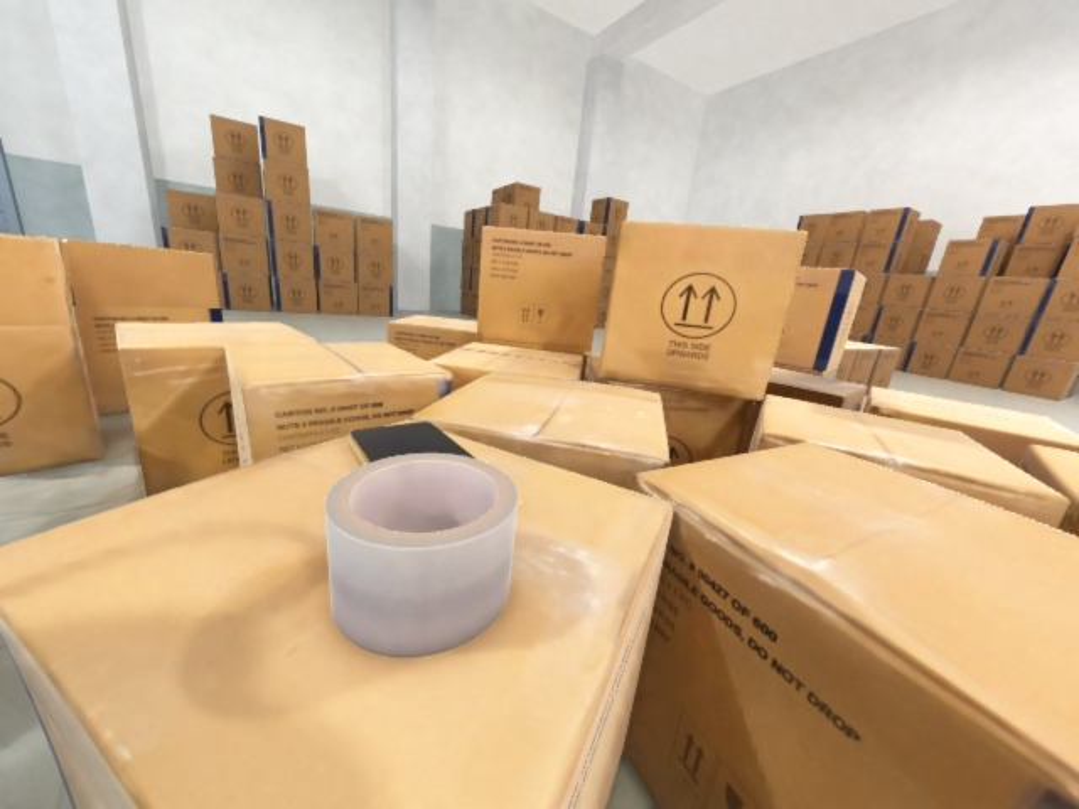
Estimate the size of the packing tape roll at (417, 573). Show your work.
True size ≈ 11.1 cm
Edges: (421, 453), (421, 656)
Size in the image = 656 - 453 = 203 px
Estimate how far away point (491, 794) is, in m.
0.141
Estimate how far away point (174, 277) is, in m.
1.234
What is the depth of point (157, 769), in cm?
14.3
